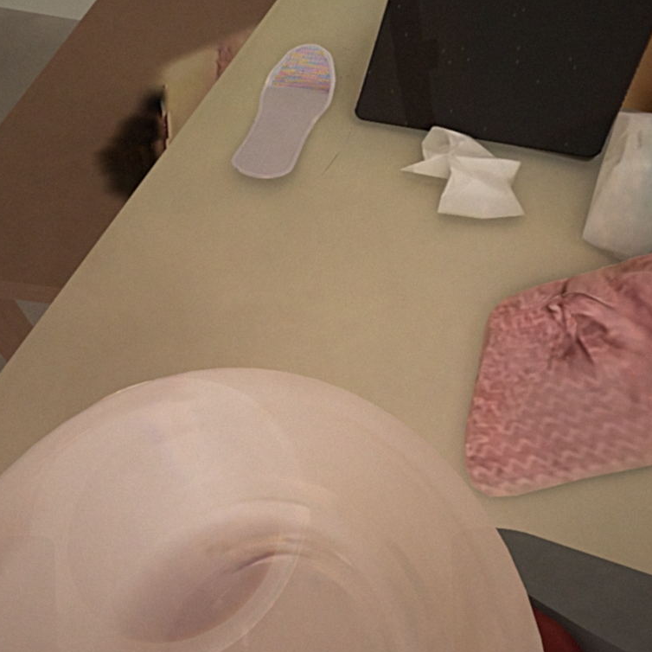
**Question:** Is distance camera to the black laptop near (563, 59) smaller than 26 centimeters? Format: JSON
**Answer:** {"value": false}

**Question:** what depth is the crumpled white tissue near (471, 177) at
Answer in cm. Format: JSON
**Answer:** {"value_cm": 50.5}

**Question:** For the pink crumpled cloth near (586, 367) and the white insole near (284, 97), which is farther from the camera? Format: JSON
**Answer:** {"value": "white insole"}

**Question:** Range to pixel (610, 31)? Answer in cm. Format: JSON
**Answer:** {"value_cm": 54.0}

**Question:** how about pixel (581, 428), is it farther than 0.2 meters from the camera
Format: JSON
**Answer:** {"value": true}

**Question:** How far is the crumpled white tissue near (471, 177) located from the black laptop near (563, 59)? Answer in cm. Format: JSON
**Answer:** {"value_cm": 16.6}

